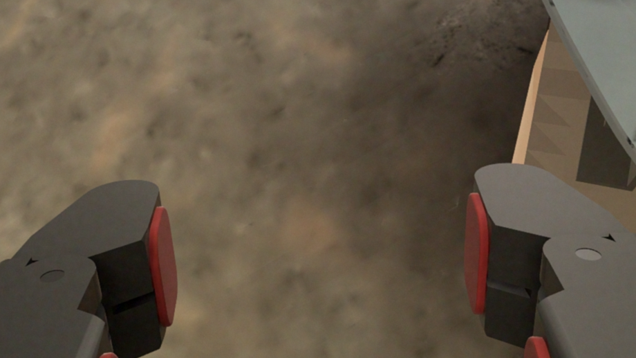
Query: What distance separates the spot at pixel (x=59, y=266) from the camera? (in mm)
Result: Around 160 mm
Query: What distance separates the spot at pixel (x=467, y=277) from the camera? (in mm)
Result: Around 207 mm
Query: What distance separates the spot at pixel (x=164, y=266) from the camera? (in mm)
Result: Around 192 mm
